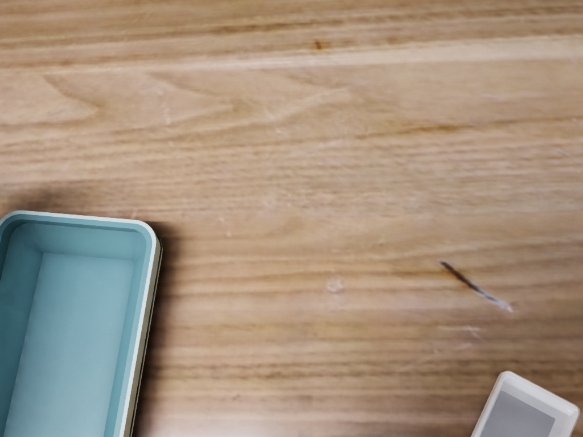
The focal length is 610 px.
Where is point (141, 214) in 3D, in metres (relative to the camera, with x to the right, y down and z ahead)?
(-0.074, -0.002, 0.299)

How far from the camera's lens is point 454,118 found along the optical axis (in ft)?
0.980

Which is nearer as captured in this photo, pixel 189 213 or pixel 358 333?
pixel 358 333

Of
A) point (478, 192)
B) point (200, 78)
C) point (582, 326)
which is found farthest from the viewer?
point (200, 78)

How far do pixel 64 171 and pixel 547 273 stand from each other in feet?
0.786

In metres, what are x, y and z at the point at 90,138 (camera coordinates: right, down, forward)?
(-0.104, -0.041, 0.313)

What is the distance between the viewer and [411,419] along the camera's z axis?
0.263m

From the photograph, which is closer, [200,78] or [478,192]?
[478,192]

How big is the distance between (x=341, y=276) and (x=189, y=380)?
0.277 feet

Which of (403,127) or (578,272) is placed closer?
(578,272)

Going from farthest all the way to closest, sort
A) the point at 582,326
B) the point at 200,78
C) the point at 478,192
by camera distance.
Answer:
the point at 200,78 > the point at 478,192 > the point at 582,326

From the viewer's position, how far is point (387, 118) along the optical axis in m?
0.302

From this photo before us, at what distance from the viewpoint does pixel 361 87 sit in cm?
30.7

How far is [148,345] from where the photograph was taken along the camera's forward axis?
0.282 meters

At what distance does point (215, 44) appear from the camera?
322 millimetres

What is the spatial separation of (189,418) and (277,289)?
69 millimetres

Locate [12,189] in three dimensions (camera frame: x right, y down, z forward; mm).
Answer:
(-142, -15, 309)

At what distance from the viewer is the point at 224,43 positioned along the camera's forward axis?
321mm

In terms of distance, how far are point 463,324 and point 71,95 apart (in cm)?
22.9

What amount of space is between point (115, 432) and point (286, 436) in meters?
0.072

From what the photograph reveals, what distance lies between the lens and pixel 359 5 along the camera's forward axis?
0.320 meters

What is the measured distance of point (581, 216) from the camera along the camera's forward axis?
280 millimetres

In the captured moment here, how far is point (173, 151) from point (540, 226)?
7.10 inches
